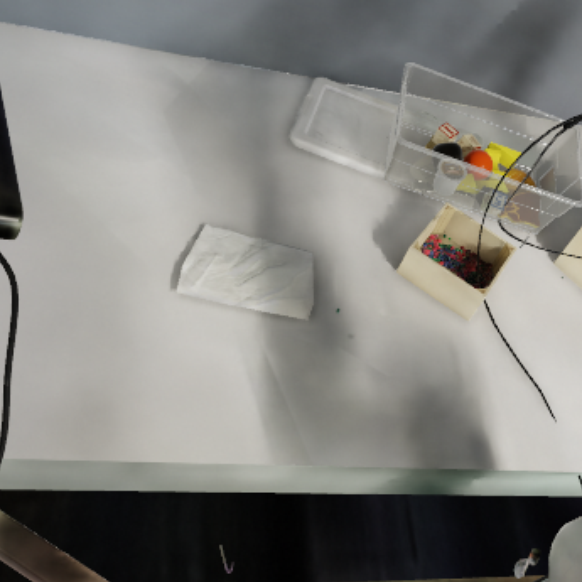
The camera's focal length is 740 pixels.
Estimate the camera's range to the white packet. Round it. 102 centimeters
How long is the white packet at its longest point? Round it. 18 centimeters
